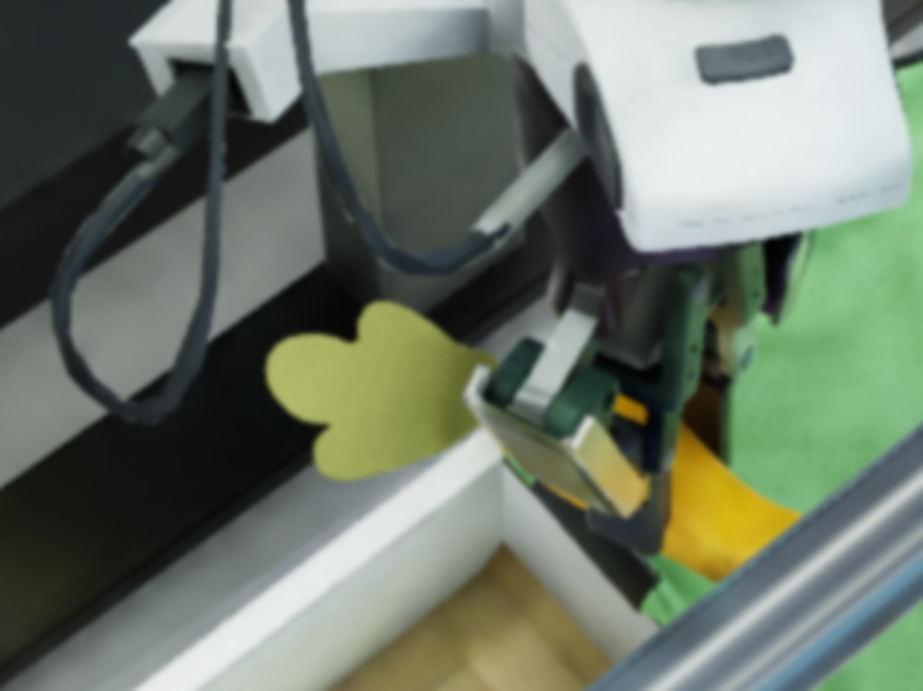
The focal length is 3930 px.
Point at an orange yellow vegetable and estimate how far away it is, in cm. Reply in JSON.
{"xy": [420, 393], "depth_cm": 106.0}
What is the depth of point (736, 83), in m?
0.845
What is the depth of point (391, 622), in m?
1.184
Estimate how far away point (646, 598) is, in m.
1.108
